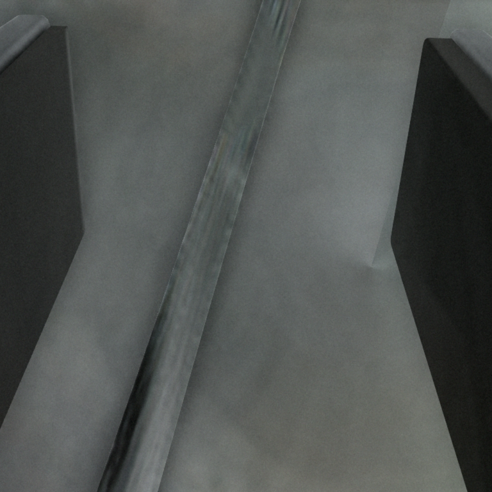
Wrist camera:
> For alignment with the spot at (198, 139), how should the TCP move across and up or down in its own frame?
Left: 0.9 cm, down: 1.6 cm
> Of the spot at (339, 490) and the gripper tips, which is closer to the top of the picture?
The gripper tips
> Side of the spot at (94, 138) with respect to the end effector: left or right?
Left
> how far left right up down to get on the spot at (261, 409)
Right: 0.4 cm, down: 5.5 cm
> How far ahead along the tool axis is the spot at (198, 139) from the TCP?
Roughly 3.9 cm
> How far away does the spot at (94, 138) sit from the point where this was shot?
Roughly 12.9 cm
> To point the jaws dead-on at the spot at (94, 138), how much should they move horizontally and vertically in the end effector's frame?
Left: 2.7 cm, down: 1.4 cm
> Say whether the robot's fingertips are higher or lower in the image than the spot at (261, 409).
Higher
